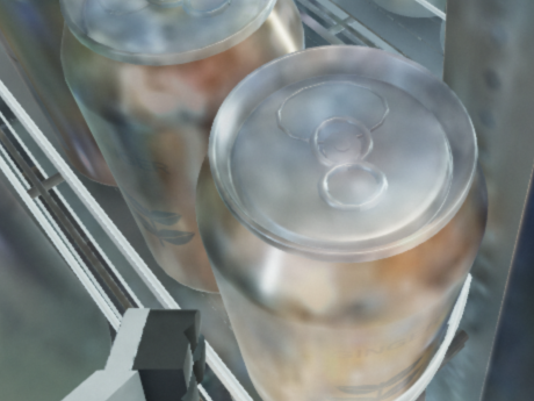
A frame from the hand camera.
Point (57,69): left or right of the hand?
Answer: left
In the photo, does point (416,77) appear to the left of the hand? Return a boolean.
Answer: false
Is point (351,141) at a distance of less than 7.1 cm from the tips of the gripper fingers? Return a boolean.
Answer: true
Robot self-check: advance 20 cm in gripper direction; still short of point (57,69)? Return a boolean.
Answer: false
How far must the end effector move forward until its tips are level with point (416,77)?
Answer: 3.4 cm
